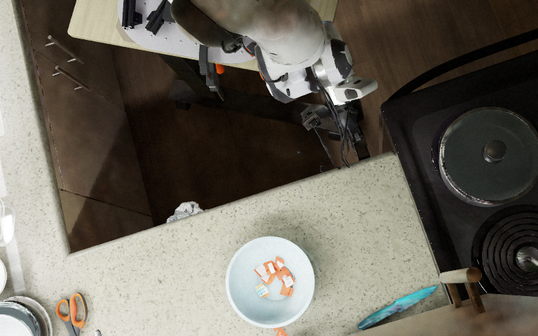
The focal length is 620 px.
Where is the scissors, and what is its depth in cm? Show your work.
Position in the image: (75, 325)
Edge pixels: (66, 298), (81, 328)
Size in pixels = sqrt((81 - 66)**2 + (328 - 298)**2) = 34 px
Real size ~ 7.7 cm
Depth = focal length * real size / size in pixels = 620 * 7.7 / 34 = 140.4 cm
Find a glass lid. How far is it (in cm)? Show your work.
Position in the image: (507, 152)
Edge pixels: (488, 106), (488, 204)
Size in pixels = 204 - 106 = 98 px
Real size ~ 19.0 cm
Depth = focal length * real size / size in pixels = 620 * 19.0 / 98 = 120.2 cm
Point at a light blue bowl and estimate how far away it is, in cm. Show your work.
Position in the image: (242, 291)
Edge pixels: (270, 236), (270, 328)
Size in pixels = 328 - 236 = 92 px
Real size ~ 18.5 cm
Depth = focal length * real size / size in pixels = 620 * 18.5 / 92 = 124.7 cm
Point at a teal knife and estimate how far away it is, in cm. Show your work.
Position in the image: (368, 323)
Edge pixels: (357, 327), (399, 304)
Size in pixels = sqrt((399 - 357)**2 + (327 - 304)**2) = 48 px
Real size ~ 9.8 cm
Depth = focal length * real size / size in pixels = 620 * 9.8 / 48 = 126.6 cm
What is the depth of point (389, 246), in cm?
131.4
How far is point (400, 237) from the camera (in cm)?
131.4
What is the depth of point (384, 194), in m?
1.336
